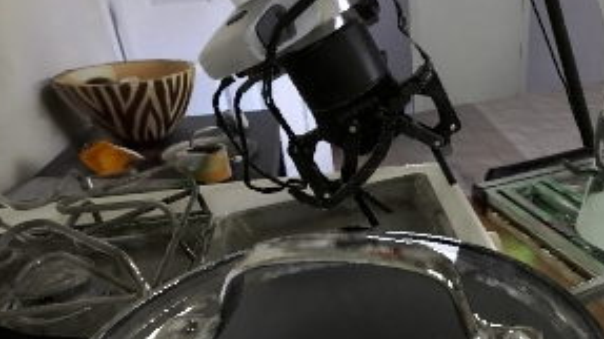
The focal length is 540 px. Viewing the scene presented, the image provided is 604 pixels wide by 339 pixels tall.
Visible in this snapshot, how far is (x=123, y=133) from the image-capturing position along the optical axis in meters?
1.48

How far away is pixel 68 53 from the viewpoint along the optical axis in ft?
5.48

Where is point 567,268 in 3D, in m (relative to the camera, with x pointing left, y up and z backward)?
(-0.317, -0.116, -0.587)

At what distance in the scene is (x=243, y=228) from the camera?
61.7 centimetres

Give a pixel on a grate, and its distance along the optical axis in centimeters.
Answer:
(17,205), 53.9 centimeters

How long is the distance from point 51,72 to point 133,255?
106.6 centimetres

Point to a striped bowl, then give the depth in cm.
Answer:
(112,116), 142.8 cm

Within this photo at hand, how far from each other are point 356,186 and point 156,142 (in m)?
1.12

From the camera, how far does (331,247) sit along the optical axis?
150mm

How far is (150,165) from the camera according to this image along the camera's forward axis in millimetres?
1352

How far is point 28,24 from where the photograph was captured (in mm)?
1499

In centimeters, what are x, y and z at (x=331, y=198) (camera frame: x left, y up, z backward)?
(-2.9, -2.7, -48.5)

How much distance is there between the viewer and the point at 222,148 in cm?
124.4

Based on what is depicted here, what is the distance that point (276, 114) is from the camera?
45.8 cm
